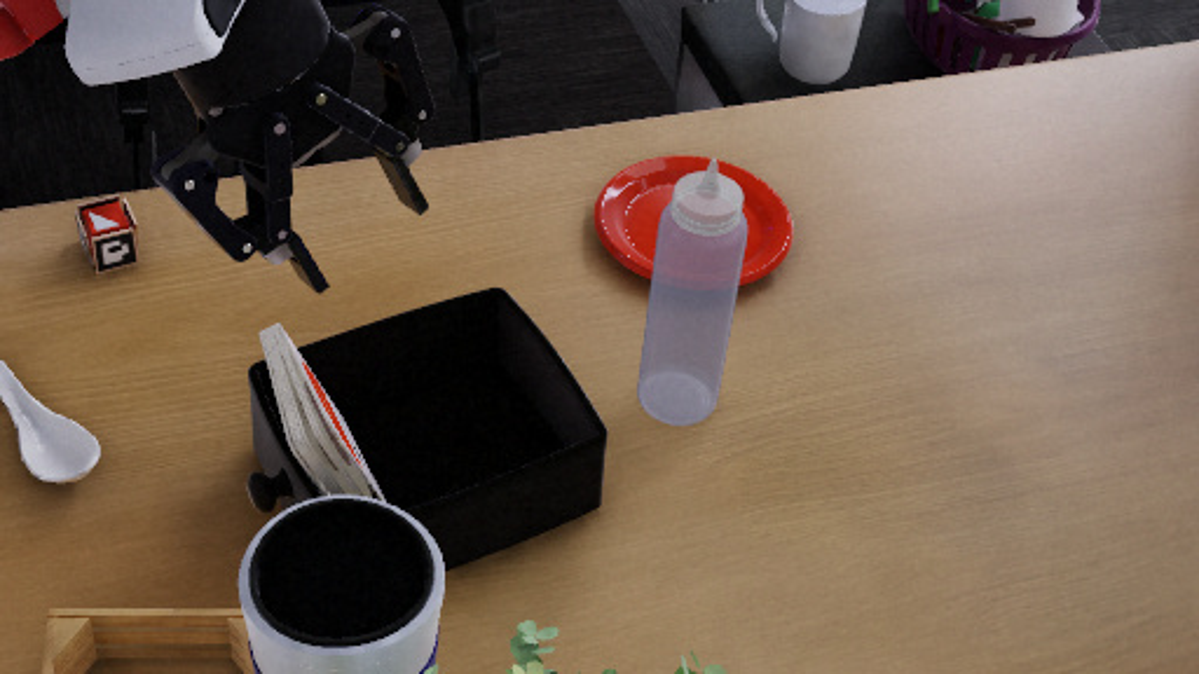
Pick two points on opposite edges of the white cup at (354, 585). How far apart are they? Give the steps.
Actual span ≈ 8.9 cm
Edge pixels: (238, 585), (444, 585)
Span in the image = 444 - 238 = 206 px
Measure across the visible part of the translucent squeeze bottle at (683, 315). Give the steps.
Actual span ≈ 5.0 cm
Edge pixels: (646, 309), (730, 323)
Span in the image = √((730 - 646)² + (323 - 309)²) = 85 px
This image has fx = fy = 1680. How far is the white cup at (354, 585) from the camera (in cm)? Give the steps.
Distance = focal length · actual span / span in the image = 1680 · 8.9 / 206 = 72.6 cm
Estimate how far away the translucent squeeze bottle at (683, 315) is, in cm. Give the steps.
Distance = focal length · actual span / span in the image = 1680 · 5.0 / 85 = 98.8 cm
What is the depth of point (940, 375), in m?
1.088
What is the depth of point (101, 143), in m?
2.248
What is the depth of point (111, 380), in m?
1.025
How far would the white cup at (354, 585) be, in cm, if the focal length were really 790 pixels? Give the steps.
Distance = focal length · actual span / span in the image = 790 · 8.9 / 206 = 34.1 cm
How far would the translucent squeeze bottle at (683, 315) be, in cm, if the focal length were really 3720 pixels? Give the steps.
Distance = focal length · actual span / span in the image = 3720 · 5.0 / 85 = 218.8 cm
